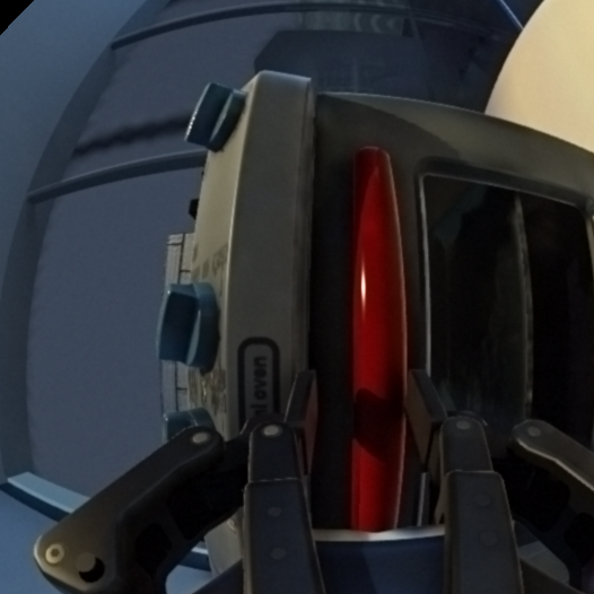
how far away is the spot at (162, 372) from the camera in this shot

It's about 39.8 cm away.

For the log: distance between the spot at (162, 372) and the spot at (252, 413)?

Roughly 33.0 cm in a straight line.

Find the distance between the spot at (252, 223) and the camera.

13.2 cm or so.

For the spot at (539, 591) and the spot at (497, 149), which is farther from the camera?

The spot at (497, 149) is deeper.

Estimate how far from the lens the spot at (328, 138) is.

Close to 17.0 cm.

